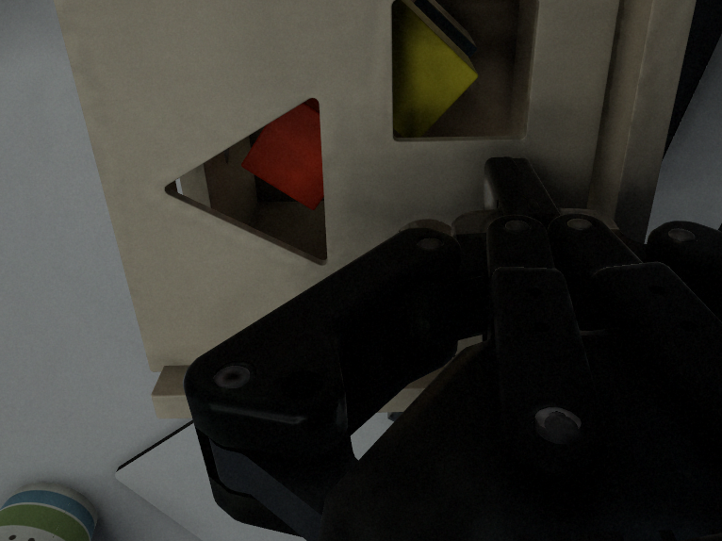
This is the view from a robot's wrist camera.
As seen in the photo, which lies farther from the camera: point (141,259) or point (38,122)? point (38,122)
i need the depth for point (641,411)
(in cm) ~8.2 cm
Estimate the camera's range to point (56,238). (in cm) ~32.7 cm
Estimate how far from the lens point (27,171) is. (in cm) ~30.8 cm
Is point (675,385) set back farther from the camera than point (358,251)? nope
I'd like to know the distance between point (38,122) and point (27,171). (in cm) ~2.7 cm
